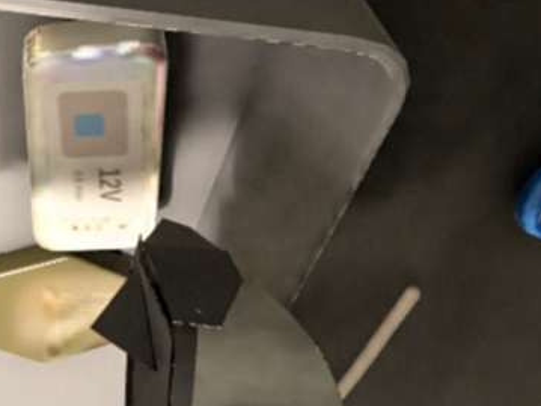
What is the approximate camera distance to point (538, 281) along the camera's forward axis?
258 mm

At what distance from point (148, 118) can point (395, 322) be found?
106 mm

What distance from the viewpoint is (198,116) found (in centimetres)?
19.0

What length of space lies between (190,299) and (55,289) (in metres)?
0.10

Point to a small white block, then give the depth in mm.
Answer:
(98, 195), 185 mm

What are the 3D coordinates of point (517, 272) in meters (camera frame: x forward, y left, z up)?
(0.253, -0.059, -0.017)

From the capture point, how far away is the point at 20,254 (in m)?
0.21

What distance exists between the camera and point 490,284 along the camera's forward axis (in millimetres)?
256

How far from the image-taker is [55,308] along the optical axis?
218 mm

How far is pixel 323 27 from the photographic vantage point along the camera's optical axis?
0.436 feet

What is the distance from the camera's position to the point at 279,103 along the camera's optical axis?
17.6 cm

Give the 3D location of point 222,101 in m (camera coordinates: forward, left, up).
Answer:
(0.188, 0.010, 0.020)

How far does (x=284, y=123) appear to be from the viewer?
17.4 cm

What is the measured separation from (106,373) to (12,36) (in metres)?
0.12

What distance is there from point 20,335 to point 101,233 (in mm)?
47
